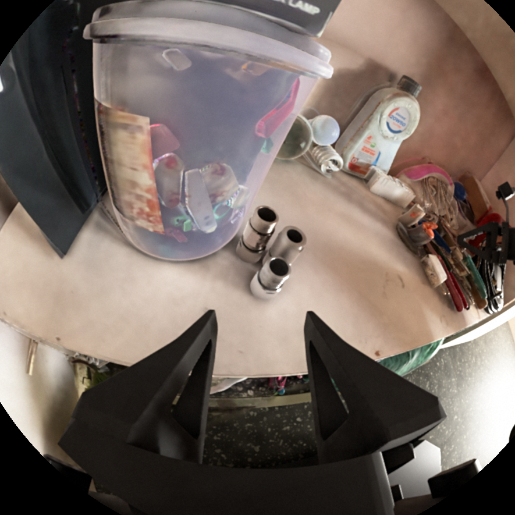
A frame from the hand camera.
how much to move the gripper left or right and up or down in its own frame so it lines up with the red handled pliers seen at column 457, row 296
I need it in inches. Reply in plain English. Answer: The sideways and vertical offset from the gripper's axis to the red handled pliers seen at column 457, row 296 is 14.1 inches to the right and 5.6 inches down.
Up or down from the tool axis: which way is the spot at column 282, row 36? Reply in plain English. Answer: For pointing at the spot at column 282, row 36, the required vertical shift in the gripper's frame is up.
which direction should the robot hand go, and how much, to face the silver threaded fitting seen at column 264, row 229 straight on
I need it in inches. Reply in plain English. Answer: In the wrist camera view, aligning the jaws with the silver threaded fitting seen at column 264, row 229 takes a move of 0.1 inches to the right and 0.5 inches up.
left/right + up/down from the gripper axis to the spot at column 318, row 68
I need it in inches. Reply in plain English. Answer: To center the spot at column 318, row 68 on the tool axis, the gripper moves 1.1 inches to the right and 4.8 inches up.
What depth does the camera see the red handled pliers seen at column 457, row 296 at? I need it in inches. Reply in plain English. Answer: The camera depth at the red handled pliers seen at column 457, row 296 is 11.5 inches.
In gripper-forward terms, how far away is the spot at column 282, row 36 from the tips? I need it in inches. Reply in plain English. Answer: The gripper's remaining advance to be level with the spot at column 282, row 36 is 0.5 inches.
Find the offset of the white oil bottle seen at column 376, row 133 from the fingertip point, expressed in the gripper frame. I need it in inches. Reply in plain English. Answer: From the current fingertip position, the white oil bottle seen at column 376, row 133 is reached by moving 8.8 inches to the right, 4.6 inches up and 13.0 inches forward.
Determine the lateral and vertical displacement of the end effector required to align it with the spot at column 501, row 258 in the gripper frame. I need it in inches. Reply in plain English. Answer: In the gripper's frame, pointing the fingers straight at the spot at column 501, row 258 calls for a shift of 14.2 inches to the right and 1.2 inches down.
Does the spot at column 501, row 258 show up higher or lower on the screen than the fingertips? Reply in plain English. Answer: The spot at column 501, row 258 is higher in the shot.
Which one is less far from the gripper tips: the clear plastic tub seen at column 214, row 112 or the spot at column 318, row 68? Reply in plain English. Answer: Of the clear plastic tub seen at column 214, row 112 and the spot at column 318, row 68, the one the claw is nearest to is the clear plastic tub seen at column 214, row 112.
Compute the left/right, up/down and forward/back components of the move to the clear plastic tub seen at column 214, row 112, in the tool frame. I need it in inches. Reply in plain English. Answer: The hand-frame displacement from the fingertips to the clear plastic tub seen at column 214, row 112 is 0.8 inches to the left, 3.8 inches up and 0.9 inches forward.
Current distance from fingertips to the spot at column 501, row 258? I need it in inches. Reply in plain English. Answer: The separation between the fingertips and the spot at column 501, row 258 measures 14.6 inches.
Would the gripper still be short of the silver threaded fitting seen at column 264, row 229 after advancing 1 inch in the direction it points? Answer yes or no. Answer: yes
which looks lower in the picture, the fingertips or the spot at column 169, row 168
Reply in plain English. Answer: The fingertips are lower in the picture.
